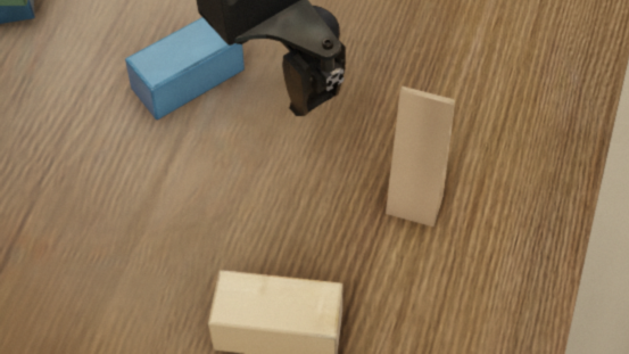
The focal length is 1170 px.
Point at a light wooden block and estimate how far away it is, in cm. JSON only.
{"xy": [256, 309], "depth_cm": 57.5}
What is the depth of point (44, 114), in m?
0.681
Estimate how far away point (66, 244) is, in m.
0.629
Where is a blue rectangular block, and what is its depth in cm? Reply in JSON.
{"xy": [171, 67], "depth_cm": 66.6}
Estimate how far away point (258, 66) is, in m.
0.704
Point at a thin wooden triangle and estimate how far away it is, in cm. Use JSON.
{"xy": [425, 140], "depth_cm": 59.7}
